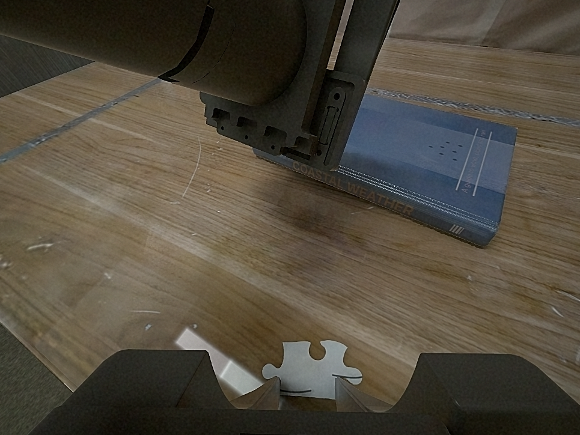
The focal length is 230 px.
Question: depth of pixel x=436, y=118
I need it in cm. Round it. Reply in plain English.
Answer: 27 centimeters.

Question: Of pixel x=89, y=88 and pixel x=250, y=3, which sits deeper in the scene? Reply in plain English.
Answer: Pixel x=89, y=88, by depth.

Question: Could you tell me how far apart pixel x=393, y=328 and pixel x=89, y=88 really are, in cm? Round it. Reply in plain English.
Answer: Somewhere around 60 centimeters.

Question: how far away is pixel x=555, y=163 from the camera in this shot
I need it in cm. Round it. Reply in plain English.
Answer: Close to 25 centimeters.

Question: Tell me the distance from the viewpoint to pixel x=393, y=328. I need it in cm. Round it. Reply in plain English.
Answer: About 15 centimeters from the camera.

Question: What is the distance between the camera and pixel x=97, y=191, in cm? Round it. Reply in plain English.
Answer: It's roughly 26 centimeters from the lens.

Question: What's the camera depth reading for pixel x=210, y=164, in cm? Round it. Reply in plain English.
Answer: 28 centimeters, roughly.

